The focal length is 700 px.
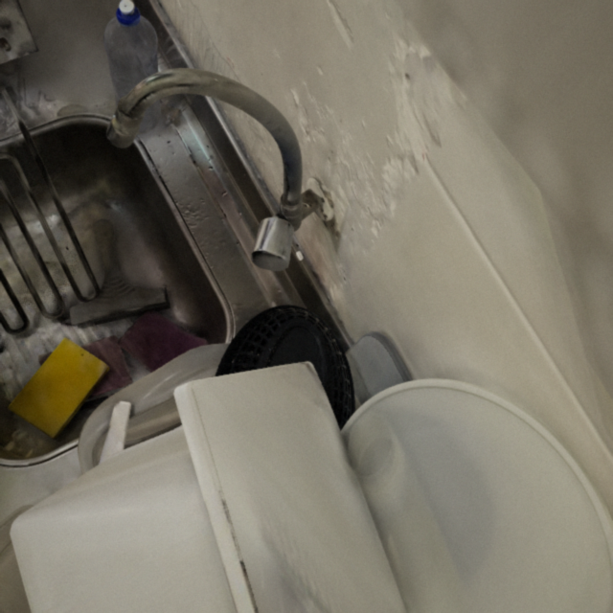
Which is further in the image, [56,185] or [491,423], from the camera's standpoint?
[56,185]

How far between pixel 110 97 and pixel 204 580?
708 mm

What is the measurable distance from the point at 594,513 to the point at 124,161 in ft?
2.600

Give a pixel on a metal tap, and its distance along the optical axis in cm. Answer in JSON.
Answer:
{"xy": [124, 119], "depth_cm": 55.3}

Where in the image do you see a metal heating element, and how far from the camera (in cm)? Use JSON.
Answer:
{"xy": [43, 225], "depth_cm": 89.9}

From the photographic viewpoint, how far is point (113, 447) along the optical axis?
72.3 centimetres

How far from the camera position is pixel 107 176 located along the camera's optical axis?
3.466 feet

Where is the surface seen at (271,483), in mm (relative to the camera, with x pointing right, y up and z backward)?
(-26, -133, -529)

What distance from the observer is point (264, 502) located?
51.3cm

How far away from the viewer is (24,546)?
53.3cm

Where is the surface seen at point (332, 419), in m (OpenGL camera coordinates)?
(0.024, -0.104, -0.650)

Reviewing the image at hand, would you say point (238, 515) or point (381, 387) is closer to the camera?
point (238, 515)

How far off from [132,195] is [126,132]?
19.57 inches

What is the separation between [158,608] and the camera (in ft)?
1.632

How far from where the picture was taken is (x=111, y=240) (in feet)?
3.403

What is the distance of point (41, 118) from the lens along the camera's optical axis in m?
0.943

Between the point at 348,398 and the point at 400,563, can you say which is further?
the point at 348,398

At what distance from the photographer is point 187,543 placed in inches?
19.47
